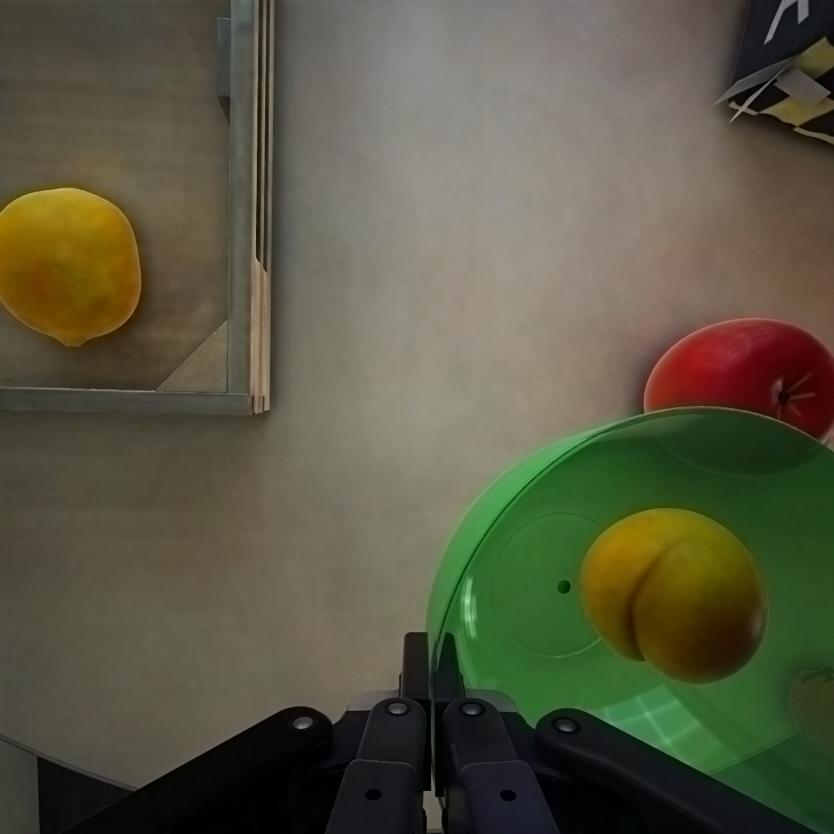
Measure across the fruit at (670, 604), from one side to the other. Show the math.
Real size ≈ 5.4 cm
Edge pixels: (646, 661), (709, 518)
Size in pixels = √((709 - 646)² + (661 - 518)²) = 156 px
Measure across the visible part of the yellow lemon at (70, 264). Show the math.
Real size ≈ 6.3 cm
Edge pixels: (70, 187), (70, 347)
Size in pixels = 347 - 187 = 160 px
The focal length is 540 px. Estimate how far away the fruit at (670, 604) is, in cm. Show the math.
Depth = focal length · real size / size in pixels = 540 · 5.4 / 156 = 18.7 cm
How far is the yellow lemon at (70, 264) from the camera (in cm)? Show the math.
Depth = focal length · real size / size in pixels = 540 · 6.3 / 160 = 21.3 cm
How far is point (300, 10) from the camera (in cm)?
26.4
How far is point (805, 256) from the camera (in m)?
0.30
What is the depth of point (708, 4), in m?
0.29
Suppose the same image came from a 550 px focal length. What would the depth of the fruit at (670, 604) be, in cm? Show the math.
Depth = focal length · real size / size in pixels = 550 · 5.4 / 156 = 19.0 cm
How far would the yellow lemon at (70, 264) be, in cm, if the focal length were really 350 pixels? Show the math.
Depth = focal length · real size / size in pixels = 350 · 6.3 / 160 = 13.8 cm
